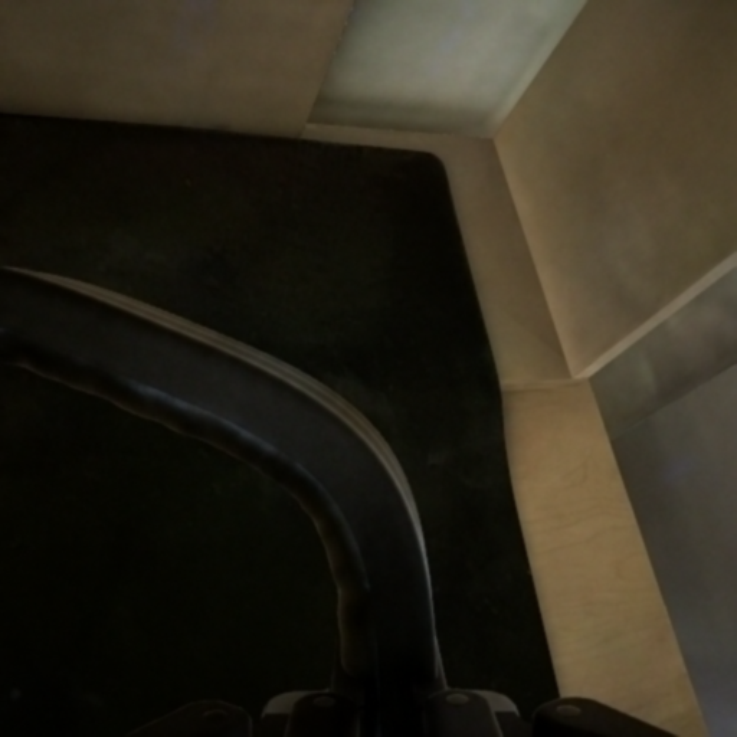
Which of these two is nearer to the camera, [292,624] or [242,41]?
[292,624]

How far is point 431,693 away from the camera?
0.15 m

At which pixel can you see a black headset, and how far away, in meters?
(215, 377), 0.155 meters

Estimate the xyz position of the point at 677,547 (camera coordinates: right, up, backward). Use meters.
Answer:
(0.398, -0.231, -1.071)

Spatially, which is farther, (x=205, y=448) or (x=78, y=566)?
(x=205, y=448)

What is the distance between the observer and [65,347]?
0.16 metres

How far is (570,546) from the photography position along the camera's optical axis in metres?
0.63

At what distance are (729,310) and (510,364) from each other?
0.52m

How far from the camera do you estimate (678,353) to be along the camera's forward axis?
1127 mm

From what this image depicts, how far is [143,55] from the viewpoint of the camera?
57.5 centimetres

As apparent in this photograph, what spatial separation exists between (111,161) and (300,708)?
0.54 metres

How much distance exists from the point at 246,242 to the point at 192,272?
0.171ft

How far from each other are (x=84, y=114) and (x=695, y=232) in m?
0.44

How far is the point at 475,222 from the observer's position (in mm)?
717

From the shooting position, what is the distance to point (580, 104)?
0.65 meters

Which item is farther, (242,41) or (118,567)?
(242,41)

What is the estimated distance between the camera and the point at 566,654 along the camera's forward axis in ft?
1.93

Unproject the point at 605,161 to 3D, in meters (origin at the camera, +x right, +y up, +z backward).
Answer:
(0.179, 0.156, -0.628)
